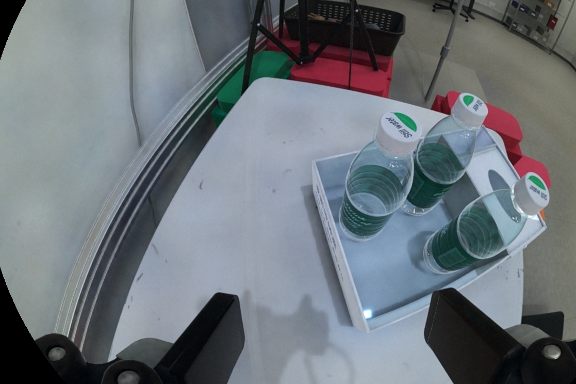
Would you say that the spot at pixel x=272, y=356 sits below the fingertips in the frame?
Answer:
yes
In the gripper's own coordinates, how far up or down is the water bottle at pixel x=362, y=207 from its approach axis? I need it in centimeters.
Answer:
up 1.5
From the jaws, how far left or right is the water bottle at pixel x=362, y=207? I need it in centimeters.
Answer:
right 3.3
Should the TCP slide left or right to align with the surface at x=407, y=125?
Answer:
right
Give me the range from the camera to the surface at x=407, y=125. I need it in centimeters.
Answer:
15.2
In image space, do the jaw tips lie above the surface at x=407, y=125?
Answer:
no
